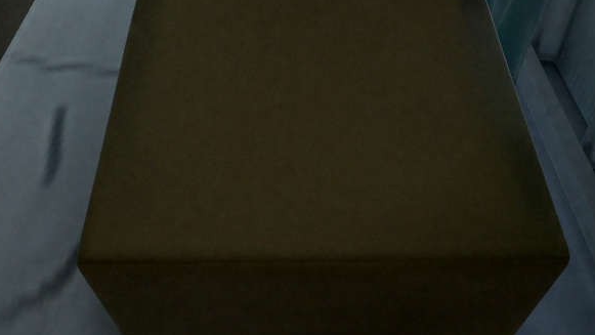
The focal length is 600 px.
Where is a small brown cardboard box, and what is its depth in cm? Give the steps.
Location: (291, 190)
Edges: (104, 134), (531, 134)
Apparent span = 531 - 104 = 427 px
True span ≈ 5.4 cm
Depth = focal length · true span / apparent span = 600 · 5.4 / 427 = 7.6 cm
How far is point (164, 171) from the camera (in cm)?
7.3
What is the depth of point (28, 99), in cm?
14.5
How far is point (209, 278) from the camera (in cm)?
6.7
